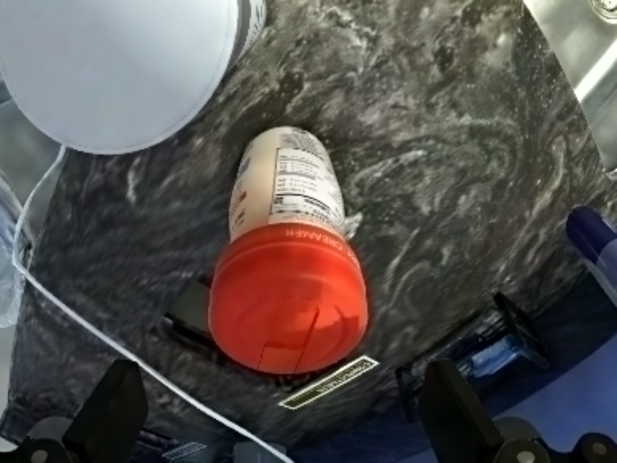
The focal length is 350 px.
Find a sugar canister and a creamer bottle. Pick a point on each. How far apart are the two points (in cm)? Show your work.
Sugar canister: pixel (73, 40), depth ≈ 7.4 cm
Creamer bottle: pixel (293, 156), depth ≈ 21.2 cm
Gap across the image ≈ 6.3 cm
Depth gap = 21.2 - 7.4 = 13.8 cm
Straight-line distance = sqrt(gap across the image^2 + depth gap^2) = sqrt(6.3^2 + 13.8^2) = 15.2 cm
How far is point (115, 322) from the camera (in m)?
0.413
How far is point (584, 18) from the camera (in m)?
0.305
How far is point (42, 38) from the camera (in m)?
0.072
